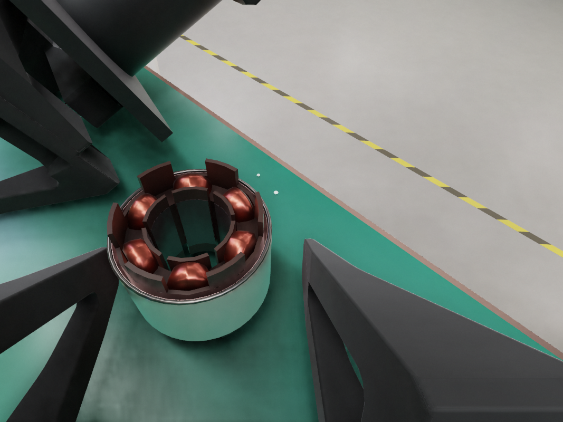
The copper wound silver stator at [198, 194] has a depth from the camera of 4.3 inches.
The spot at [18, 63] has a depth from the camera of 4.1 inches.
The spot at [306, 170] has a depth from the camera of 46.9 inches.
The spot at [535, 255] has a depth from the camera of 40.6 inches.
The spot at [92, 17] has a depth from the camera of 4.9 inches.
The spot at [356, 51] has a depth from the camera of 64.4 inches.
